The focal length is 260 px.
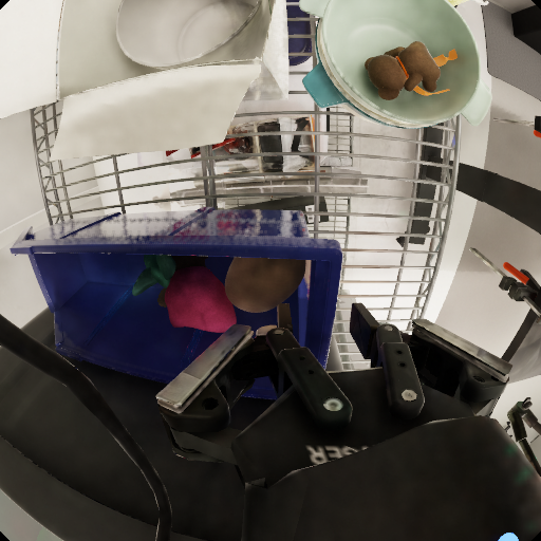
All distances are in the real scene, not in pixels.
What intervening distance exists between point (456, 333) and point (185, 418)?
1.632 metres

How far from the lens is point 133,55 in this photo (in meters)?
0.116

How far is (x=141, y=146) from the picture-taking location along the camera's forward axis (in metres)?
0.097

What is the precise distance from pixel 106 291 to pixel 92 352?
0.381 feet

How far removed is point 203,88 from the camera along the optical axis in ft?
0.286

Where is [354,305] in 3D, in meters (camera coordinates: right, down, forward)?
(0.054, 0.023, 0.159)

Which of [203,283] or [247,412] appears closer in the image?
[247,412]

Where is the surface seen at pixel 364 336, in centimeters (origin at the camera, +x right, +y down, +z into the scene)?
(5.4, 3.8, 13.9)

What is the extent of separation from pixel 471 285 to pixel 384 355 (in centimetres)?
138.6

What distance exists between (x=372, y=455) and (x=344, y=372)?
0.200 feet

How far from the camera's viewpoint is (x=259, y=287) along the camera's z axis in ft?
0.607

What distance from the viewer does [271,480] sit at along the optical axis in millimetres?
49

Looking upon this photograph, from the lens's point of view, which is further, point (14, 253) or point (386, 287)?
point (386, 287)

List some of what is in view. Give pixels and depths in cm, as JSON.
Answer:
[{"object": "pink plush radish", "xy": [212, 312], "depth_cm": 23.0}, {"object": "brown plush toy", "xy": [407, 64], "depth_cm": 12.7}]

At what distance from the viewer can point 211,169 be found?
0.873 feet

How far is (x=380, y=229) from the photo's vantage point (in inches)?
38.96

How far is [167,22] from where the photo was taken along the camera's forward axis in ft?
0.465
